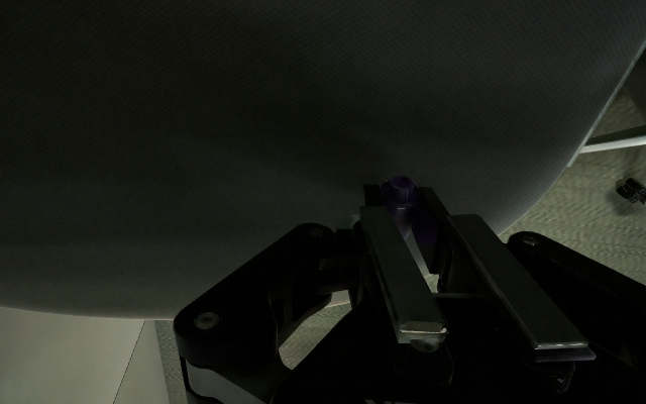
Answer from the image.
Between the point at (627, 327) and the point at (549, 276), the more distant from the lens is the point at (549, 276).
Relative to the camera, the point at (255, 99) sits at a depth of 0.16 m.
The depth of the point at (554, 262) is 0.11 m.
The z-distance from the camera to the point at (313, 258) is 0.12 m.
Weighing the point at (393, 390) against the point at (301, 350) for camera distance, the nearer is the point at (393, 390).
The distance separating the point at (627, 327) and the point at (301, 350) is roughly 1.72 m.
